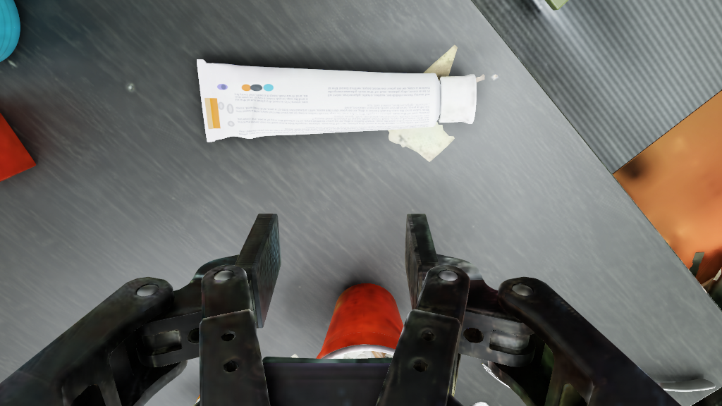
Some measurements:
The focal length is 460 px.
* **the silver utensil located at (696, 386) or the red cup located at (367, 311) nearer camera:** the red cup
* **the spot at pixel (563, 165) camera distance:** 323 millimetres
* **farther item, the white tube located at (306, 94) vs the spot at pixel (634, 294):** the spot at pixel (634, 294)
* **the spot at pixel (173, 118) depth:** 312 millimetres
